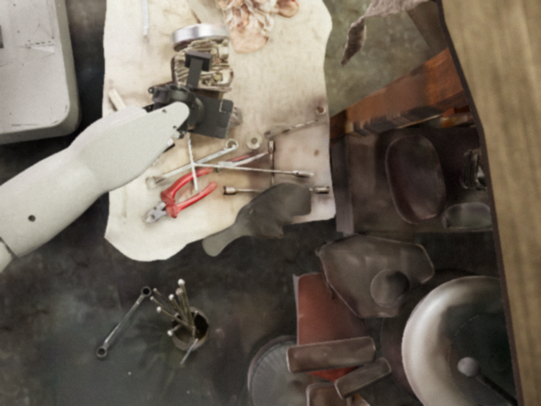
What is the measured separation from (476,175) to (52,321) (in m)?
1.098

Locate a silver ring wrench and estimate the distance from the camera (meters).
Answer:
(183, 168), 1.780 meters

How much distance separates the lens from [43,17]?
183.7cm

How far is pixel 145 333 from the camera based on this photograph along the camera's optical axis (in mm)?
2096

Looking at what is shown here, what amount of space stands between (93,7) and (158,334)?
85.1cm

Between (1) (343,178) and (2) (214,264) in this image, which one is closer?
(1) (343,178)

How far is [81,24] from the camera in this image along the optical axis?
2097mm

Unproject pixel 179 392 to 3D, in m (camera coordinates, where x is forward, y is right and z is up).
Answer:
(2.100, -0.232, -0.484)

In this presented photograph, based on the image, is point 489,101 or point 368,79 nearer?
point 489,101

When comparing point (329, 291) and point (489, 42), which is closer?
point (489, 42)

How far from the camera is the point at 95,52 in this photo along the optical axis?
2.099m

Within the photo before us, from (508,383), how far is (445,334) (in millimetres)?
170

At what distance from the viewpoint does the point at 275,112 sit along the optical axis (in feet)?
5.959

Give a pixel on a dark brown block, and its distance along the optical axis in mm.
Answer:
(336,392), 1942 mm

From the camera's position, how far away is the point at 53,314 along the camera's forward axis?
6.814ft

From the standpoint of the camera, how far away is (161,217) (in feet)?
5.874

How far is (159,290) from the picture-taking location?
210.1cm

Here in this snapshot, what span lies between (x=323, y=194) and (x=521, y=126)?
833 mm

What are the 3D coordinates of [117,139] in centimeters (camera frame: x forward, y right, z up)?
(120.8, -22.4, 9.2)

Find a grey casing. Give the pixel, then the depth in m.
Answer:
(391, 264), 1.892 m
